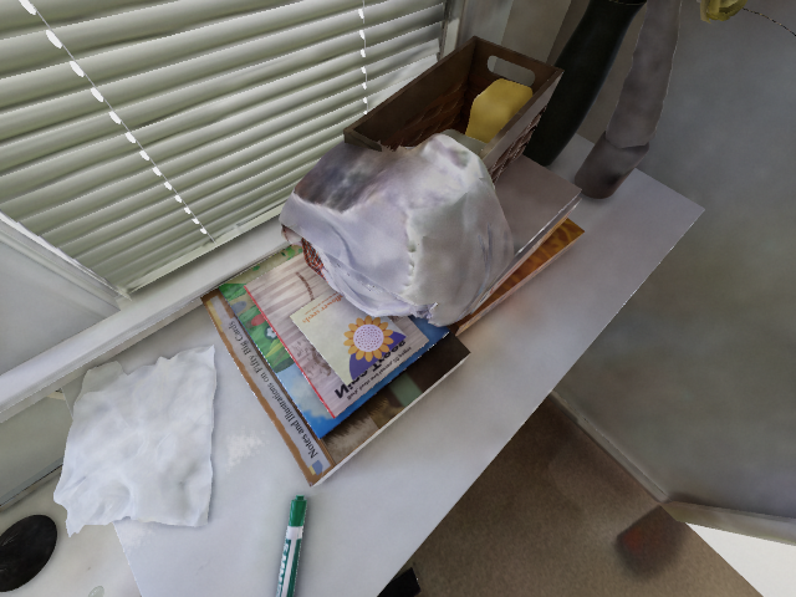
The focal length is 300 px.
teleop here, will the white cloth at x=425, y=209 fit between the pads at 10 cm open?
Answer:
No.
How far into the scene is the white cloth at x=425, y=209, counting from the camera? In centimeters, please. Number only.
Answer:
26.2
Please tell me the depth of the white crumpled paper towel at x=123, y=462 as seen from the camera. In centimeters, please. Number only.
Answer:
35.7
